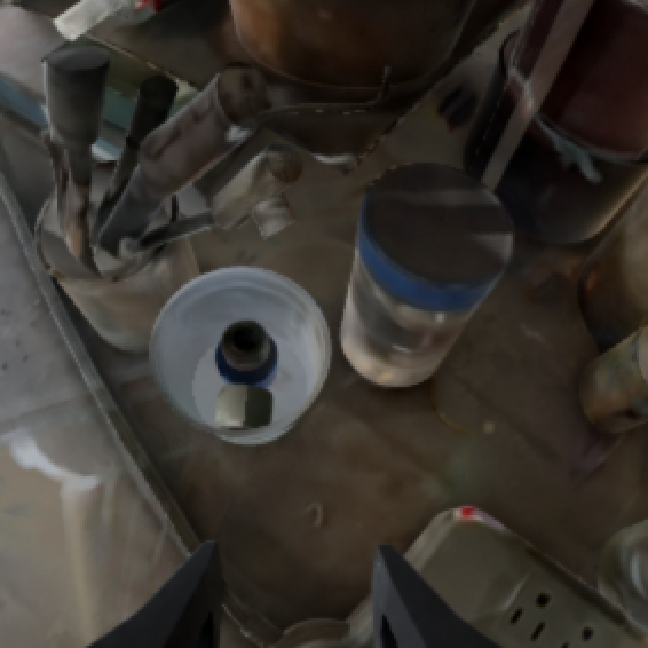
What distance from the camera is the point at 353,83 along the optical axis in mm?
155

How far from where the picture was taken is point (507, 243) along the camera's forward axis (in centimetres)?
16.9

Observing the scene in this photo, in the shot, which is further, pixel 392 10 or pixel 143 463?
pixel 143 463

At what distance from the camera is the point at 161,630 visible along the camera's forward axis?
6.4cm

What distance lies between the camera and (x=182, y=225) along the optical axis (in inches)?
6.47

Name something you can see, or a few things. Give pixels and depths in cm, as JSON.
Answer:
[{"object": "hand tools", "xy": [161, 170], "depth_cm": 14.6}]

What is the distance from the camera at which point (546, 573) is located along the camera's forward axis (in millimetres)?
191

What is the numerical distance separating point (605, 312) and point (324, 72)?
0.183 meters

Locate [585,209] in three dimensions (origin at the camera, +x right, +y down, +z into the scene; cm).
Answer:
(13.3, -6.1, 25.3)

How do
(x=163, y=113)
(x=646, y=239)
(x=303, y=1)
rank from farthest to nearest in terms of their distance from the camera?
(x=646, y=239) → (x=163, y=113) → (x=303, y=1)

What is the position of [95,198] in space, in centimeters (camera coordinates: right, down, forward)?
(-9.9, -5.7, 22.0)

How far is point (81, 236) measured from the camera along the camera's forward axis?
18.2 cm

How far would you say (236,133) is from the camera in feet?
0.421

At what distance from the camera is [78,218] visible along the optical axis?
6.99 inches

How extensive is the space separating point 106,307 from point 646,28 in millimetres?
235

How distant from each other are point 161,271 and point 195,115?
0.262 ft

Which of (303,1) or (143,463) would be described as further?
(143,463)

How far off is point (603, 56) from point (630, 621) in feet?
0.768
